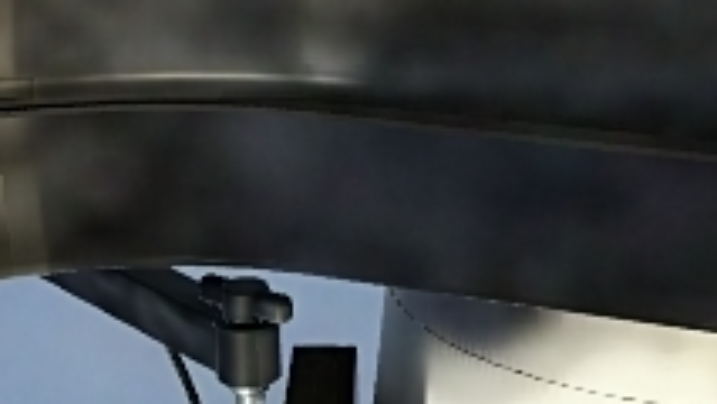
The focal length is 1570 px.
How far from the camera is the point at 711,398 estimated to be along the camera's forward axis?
0.11 metres

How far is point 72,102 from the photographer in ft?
0.39

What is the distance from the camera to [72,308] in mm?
1661

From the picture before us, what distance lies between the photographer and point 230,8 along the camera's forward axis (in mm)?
115
